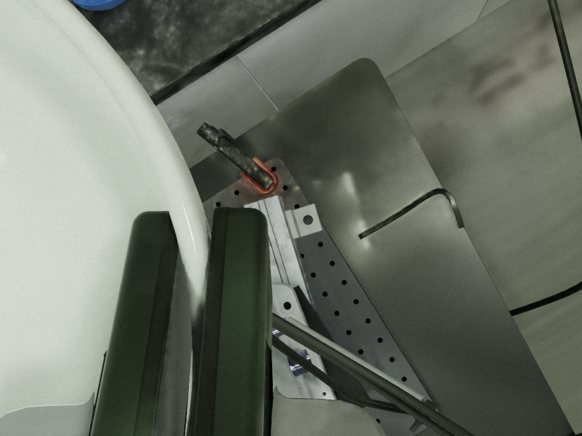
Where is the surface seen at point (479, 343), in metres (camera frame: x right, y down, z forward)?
(0.212, 0.141, 0.840)

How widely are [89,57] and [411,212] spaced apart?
77.9 centimetres

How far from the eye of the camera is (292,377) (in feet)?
2.388

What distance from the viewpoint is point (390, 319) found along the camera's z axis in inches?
33.51

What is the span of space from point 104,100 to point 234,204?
2.440 ft

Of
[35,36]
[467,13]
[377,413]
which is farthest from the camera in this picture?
[467,13]

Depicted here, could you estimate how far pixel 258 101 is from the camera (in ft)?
3.577

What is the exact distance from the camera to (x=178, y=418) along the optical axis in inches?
3.52

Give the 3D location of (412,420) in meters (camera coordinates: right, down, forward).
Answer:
(0.135, 0.228, 0.835)

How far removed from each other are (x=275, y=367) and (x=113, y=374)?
2.115 feet

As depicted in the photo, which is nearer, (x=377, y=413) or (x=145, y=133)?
(x=145, y=133)

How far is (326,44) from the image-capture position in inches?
39.53

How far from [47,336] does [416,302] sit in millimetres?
739

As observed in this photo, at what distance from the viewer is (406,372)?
2.745ft

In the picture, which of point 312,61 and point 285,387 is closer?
point 285,387

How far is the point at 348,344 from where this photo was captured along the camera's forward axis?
844 mm

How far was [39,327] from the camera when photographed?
0.453 feet

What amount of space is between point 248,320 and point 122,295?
1.5cm

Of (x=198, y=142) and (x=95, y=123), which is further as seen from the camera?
(x=198, y=142)

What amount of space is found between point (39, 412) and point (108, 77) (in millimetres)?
38

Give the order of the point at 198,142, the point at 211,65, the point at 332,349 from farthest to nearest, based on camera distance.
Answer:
the point at 198,142 > the point at 211,65 > the point at 332,349

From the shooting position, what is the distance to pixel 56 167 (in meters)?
0.132

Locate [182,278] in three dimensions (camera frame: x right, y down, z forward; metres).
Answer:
(-0.014, 0.008, 0.093)
